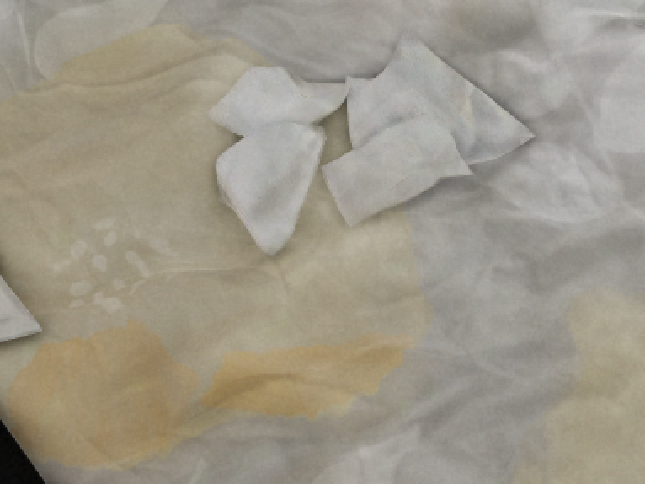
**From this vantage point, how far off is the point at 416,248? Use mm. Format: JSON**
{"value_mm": 1073}

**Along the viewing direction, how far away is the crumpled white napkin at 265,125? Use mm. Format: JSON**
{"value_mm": 1090}

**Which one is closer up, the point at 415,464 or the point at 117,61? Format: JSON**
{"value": "point at 415,464"}

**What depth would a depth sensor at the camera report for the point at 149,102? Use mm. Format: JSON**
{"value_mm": 1127}

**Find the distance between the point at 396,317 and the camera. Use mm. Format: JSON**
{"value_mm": 1086}

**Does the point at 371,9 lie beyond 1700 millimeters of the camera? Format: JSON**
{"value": false}

